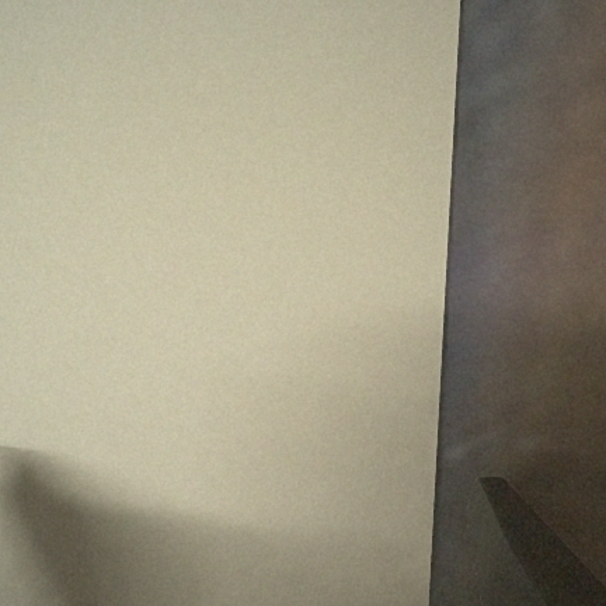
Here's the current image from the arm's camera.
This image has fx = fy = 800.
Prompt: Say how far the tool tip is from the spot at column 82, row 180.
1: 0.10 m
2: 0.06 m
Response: 2

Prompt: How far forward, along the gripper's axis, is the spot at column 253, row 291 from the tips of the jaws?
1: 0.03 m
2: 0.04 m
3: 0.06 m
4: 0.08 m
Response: 1

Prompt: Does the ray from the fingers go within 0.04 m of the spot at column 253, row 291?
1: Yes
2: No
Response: 1

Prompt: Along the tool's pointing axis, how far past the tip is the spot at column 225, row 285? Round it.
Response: 0.03 m

